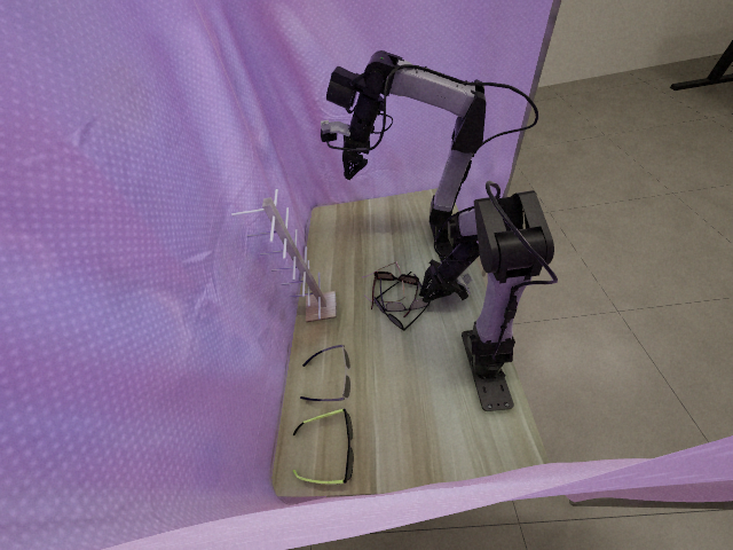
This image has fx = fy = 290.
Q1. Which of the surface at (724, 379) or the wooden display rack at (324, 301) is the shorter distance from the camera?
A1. The wooden display rack at (324, 301).

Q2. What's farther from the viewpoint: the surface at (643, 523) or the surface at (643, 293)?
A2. The surface at (643, 293).

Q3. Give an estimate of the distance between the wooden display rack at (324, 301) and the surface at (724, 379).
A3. Approx. 1.766 metres.

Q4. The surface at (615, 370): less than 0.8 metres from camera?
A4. No.

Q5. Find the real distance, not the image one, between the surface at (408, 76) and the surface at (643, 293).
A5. Approx. 1.755 metres.

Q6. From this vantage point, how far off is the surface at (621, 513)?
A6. Approx. 1.058 metres.

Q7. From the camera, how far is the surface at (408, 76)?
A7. Approx. 0.618 metres.

